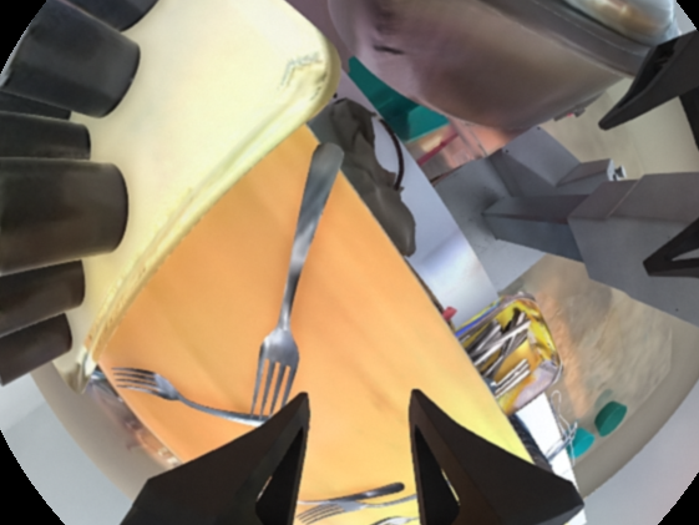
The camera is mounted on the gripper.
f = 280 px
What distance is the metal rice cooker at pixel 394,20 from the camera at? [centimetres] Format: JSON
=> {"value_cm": 16.9}
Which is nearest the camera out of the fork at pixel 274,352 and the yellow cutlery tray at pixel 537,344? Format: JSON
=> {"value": "fork"}
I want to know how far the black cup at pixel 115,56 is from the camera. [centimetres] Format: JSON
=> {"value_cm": 10.4}
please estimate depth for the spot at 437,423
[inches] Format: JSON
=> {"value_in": 2.7}
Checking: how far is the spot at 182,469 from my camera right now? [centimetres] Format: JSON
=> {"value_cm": 4.1}
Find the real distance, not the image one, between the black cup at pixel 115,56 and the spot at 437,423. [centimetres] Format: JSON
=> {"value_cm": 26.7}
